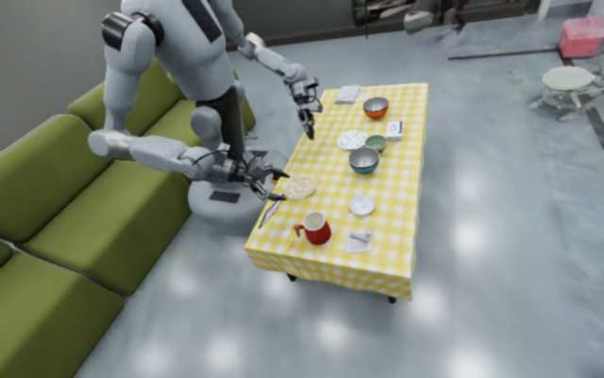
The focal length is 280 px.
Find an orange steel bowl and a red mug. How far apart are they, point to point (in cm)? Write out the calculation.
Orange steel bowl: at (372, 109), depth ≈ 143.7 cm
Red mug: at (322, 229), depth ≈ 94.1 cm
Gap in the image plane ≈ 61.0 cm
Depth gap = 143.7 - 94.1 = 49.6 cm
Straight-line distance = √(gap in the image plane² + depth gap²) = √(61.0² + 49.6²) = 78.6 cm
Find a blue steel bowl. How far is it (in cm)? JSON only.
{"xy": [366, 163], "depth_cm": 119.6}
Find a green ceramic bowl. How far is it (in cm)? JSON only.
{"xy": [380, 142], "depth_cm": 124.8}
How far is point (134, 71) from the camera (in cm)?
85.0
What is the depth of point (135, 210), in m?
1.457
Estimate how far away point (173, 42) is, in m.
0.913
